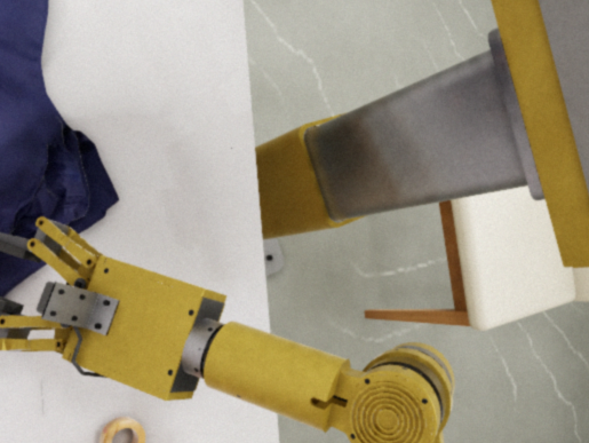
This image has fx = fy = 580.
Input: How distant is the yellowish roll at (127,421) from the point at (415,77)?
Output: 167.5 centimeters.
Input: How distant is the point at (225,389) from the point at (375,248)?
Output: 148.3 centimeters.
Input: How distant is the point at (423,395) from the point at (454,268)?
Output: 115.5 centimeters.
